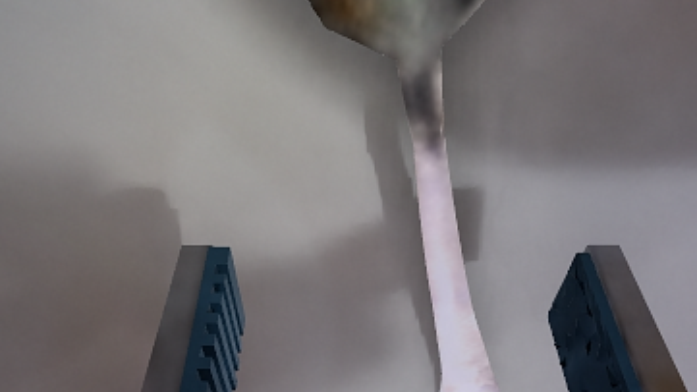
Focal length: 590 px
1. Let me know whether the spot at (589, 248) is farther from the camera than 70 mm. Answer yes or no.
yes
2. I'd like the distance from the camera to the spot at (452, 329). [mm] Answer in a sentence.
The z-distance from the camera to the spot at (452, 329) is 154 mm.
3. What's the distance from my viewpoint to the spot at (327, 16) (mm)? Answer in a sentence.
From the lens, the spot at (327, 16) is about 101 mm away.
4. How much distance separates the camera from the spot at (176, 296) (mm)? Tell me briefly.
The camera depth at the spot at (176, 296) is 99 mm.
